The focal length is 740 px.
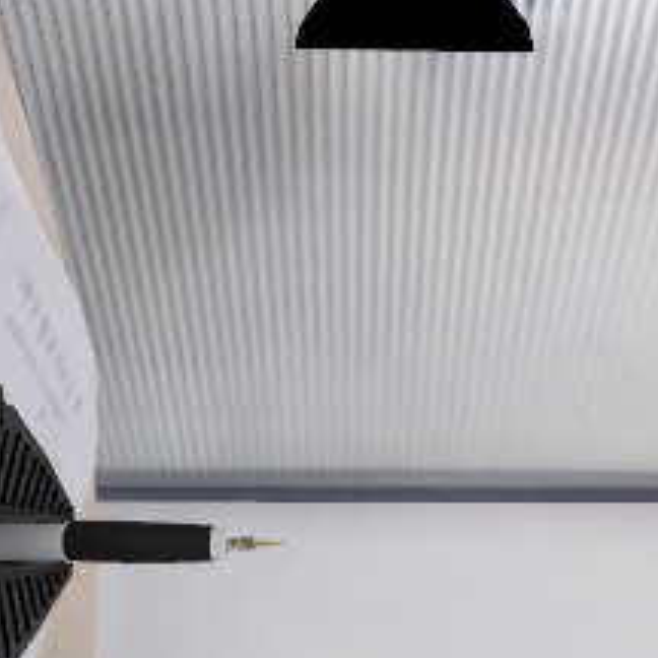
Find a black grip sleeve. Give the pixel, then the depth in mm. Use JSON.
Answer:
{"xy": [153, 540], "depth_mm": 182}

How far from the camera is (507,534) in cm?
128.2

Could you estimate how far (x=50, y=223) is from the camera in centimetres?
54.7

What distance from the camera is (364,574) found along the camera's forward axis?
47.35 inches

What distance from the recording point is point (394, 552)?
1247mm

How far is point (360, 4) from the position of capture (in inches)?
0.78

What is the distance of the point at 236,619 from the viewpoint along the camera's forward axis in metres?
1.118
